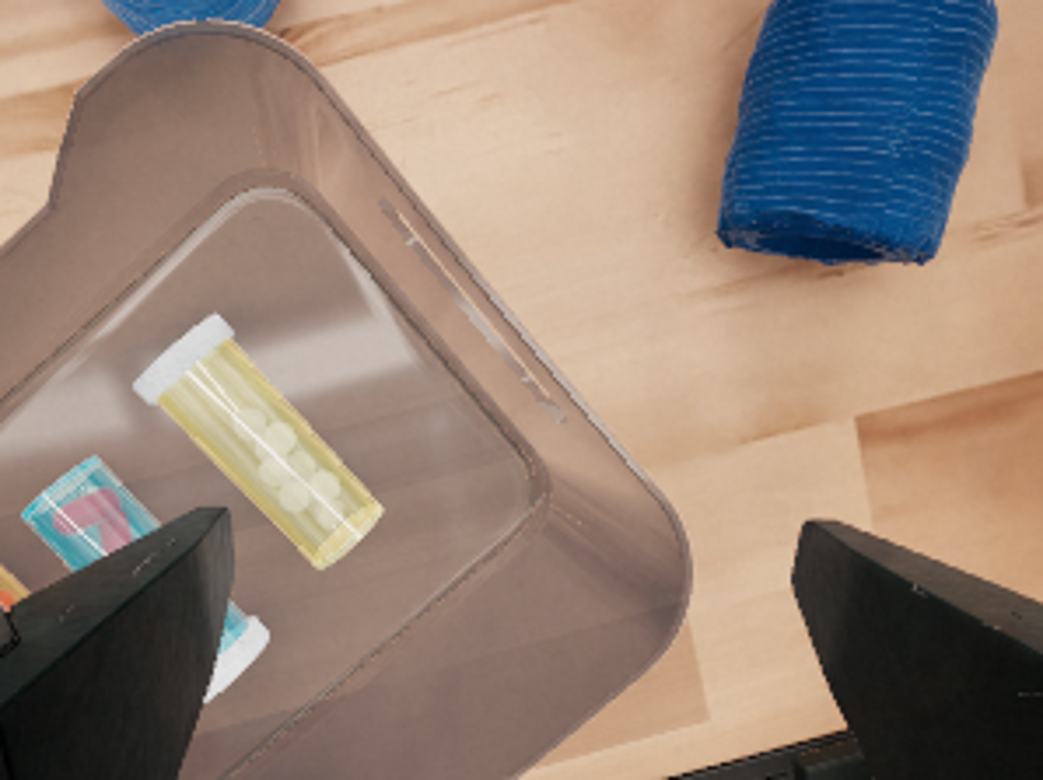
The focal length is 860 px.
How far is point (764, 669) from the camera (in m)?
0.247
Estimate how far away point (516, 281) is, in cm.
22.5
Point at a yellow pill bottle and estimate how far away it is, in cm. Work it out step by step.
Position in the image: (320, 505)
Opposite edges: (191, 367), (359, 541)
Apparent span = √((359 - 191)² + (541 - 367)²) = 242 px
Physical span ≈ 5.6 cm
Depth = focal length × physical span / apparent span = 860 × 5.6 / 242 = 19.9 cm
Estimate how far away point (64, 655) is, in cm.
6.8
